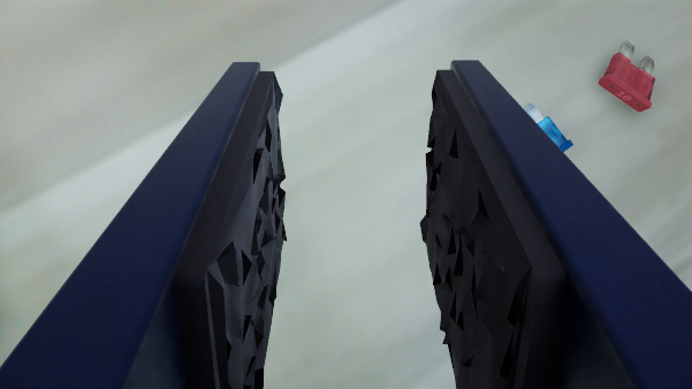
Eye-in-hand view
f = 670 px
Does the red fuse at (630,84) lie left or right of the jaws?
right
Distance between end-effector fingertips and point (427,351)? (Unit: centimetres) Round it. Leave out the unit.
12
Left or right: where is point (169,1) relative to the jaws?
left
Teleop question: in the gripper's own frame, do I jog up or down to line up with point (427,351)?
down
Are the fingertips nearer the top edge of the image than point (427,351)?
yes
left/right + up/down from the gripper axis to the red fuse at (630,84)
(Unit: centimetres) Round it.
9 to the right and 3 down
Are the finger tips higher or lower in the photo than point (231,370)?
higher
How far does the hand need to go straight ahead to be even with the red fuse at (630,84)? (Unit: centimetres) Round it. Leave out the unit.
14
